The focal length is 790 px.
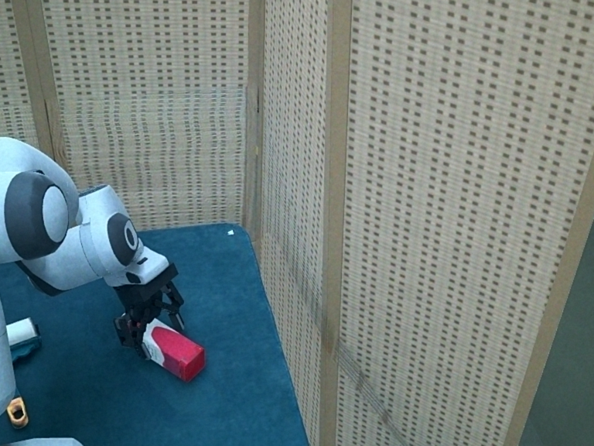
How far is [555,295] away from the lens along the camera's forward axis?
1.41 metres

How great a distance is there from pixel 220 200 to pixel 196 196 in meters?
0.07

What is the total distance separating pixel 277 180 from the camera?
6.191 feet

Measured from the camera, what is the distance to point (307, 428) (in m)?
2.14

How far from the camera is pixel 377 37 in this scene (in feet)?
4.33

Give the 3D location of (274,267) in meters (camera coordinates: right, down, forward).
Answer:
(-0.060, 0.117, 2.084)

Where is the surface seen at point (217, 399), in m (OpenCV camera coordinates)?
(-0.148, 0.331, 1.489)

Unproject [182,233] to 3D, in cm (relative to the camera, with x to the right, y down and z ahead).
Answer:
(-26.3, 2.4, 182.8)

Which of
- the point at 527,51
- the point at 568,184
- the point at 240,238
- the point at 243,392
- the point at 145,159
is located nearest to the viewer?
the point at 527,51

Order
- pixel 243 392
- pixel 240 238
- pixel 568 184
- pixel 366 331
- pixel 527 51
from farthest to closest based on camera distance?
1. pixel 240 238
2. pixel 366 331
3. pixel 243 392
4. pixel 568 184
5. pixel 527 51

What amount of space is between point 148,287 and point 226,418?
28.2 centimetres

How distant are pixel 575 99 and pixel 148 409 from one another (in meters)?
0.92

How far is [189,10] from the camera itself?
1754 mm

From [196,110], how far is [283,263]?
17.08 inches

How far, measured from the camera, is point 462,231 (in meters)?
1.45

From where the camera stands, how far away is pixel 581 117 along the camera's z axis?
1216 millimetres

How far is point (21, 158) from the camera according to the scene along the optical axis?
3.348ft

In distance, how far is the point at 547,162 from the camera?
1.29 metres

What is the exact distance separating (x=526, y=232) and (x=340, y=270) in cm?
42.1

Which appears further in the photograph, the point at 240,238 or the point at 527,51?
the point at 240,238

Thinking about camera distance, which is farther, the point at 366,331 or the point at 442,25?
the point at 366,331

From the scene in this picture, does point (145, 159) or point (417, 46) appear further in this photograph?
point (145, 159)

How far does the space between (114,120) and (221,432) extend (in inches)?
33.14
